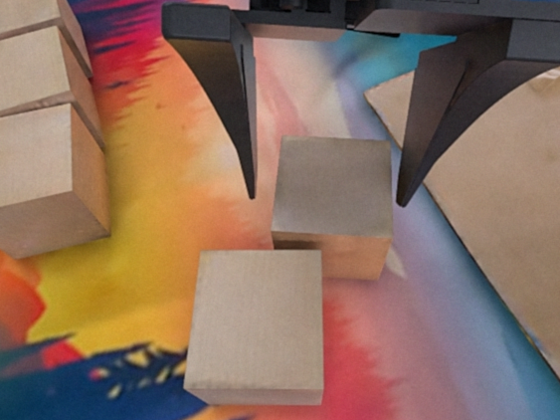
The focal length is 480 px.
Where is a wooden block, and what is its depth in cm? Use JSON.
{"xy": [315, 173], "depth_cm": 24.4}
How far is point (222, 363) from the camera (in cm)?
19.9
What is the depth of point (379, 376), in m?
0.250
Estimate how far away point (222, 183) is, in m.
0.312
